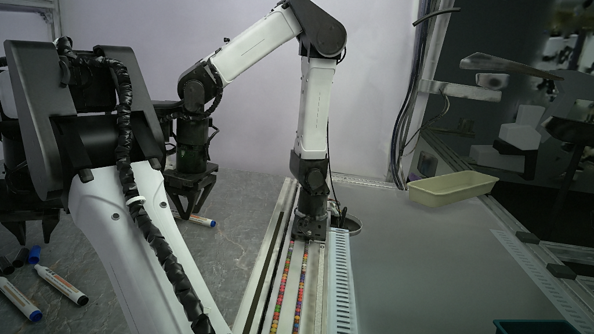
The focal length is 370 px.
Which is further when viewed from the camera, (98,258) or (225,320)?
(98,258)

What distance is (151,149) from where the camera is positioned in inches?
11.82

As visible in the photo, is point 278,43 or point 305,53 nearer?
point 278,43

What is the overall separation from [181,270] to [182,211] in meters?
0.516

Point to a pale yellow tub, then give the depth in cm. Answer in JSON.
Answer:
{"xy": [439, 193], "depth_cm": 90.6}

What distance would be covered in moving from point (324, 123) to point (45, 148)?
20.63 inches

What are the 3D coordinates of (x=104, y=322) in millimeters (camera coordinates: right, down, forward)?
(-246, 200, 469)

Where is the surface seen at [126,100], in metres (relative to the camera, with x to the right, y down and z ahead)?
(-0.139, -0.055, 0.298)

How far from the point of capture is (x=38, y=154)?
265 mm

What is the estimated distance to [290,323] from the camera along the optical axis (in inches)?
20.06

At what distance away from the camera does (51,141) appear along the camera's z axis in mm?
261

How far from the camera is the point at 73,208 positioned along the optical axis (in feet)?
0.896

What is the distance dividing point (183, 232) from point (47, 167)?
1.500 feet

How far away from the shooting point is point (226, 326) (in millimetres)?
248

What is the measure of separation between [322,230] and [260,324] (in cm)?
24.9

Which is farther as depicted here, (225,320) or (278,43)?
(278,43)

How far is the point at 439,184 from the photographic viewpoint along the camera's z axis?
3.422 ft

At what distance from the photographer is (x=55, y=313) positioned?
473 millimetres

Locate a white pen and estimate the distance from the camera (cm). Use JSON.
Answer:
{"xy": [83, 301], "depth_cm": 48.8}
